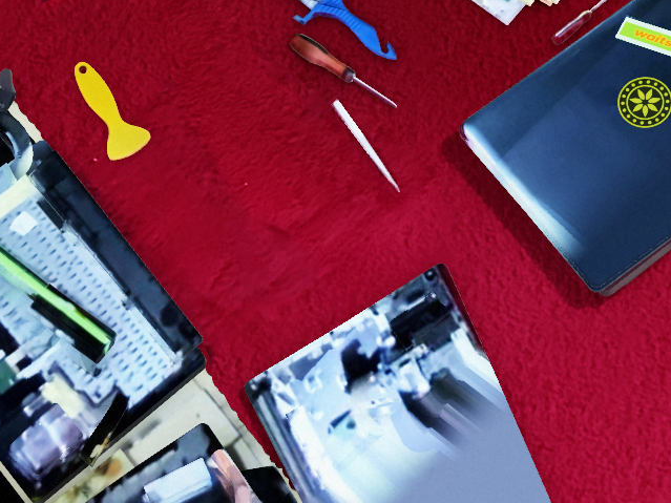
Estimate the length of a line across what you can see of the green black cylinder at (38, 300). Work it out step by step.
Physical size ≈ 4.0 cm
Opposite edges: (29, 313), (51, 284)
Size in the image = √((51 - 29)² + (313 - 284)²) = 36 px
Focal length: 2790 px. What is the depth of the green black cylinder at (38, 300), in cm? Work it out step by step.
Distance = focal length × physical size / size in the image = 2790 × 4.0 / 36 = 310.0 cm
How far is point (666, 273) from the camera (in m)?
2.981
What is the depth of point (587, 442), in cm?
292.5
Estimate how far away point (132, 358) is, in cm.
300.5
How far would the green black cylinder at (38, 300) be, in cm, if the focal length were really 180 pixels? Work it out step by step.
Distance = focal length × physical size / size in the image = 180 × 4.0 / 36 = 20.0 cm
